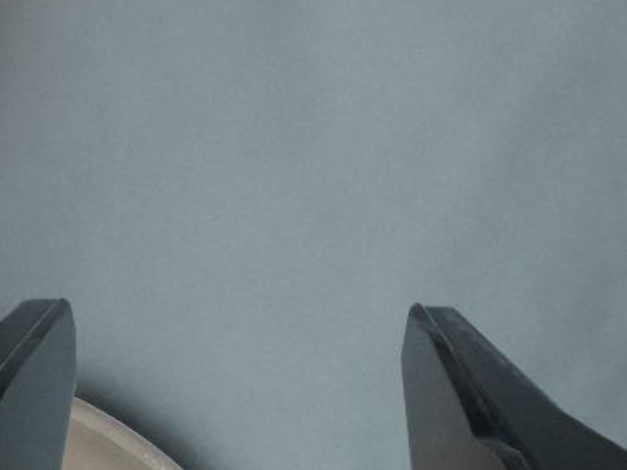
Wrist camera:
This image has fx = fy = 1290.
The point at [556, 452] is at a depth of 10.4 centimeters.
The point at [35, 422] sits 12.8 centimeters from the camera.
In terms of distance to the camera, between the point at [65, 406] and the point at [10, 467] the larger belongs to the point at [65, 406].
